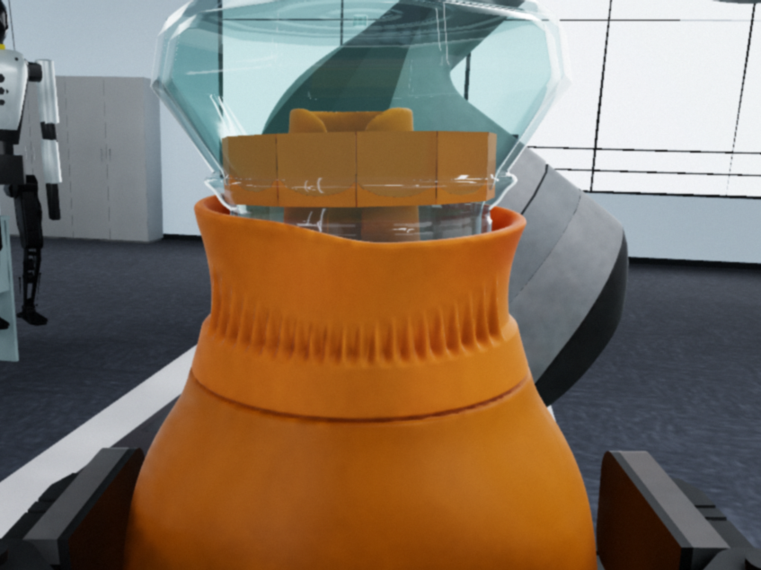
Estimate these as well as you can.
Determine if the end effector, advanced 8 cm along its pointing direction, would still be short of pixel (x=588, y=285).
Yes

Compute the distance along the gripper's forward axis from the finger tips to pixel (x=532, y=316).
18.3 cm in the pointing direction.

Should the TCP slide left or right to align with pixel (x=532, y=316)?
Pixel (x=532, y=316)? right.

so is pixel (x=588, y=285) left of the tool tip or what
No

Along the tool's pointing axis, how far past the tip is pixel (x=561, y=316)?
Pixel (x=561, y=316): 18.2 cm.

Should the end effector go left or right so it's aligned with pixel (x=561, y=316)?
From what I can see, right.

